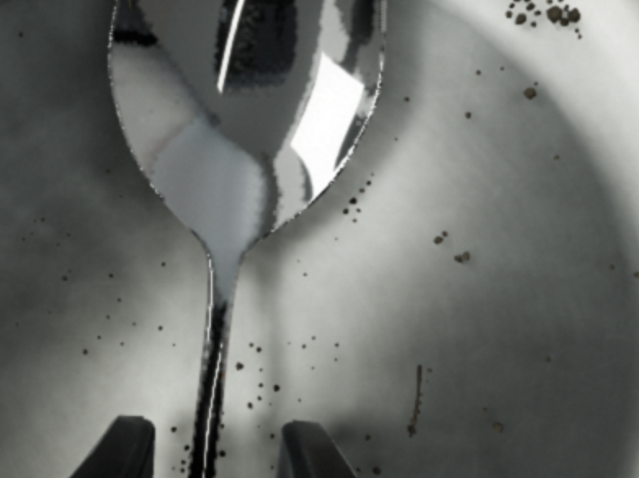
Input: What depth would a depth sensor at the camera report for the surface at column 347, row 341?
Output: 5.1 inches
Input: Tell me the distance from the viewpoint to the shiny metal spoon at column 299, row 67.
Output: 4.6 inches
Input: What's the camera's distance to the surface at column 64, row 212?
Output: 4.7 inches
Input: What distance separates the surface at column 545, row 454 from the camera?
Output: 5.4 inches
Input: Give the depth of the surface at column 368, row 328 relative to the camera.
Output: 5.1 inches
